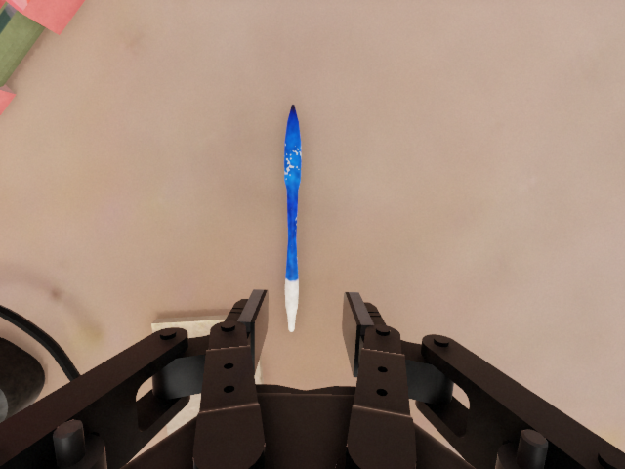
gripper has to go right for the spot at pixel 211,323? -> No
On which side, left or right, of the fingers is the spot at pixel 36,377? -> Left
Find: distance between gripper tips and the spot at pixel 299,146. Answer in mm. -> About 103 mm
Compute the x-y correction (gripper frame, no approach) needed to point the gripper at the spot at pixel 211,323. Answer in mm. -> Left: 65 mm and down: 35 mm
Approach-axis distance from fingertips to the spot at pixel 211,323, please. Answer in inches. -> About 2.4 in
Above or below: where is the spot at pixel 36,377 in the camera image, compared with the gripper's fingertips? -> Below
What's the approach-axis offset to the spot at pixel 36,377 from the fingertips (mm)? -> About 59 mm
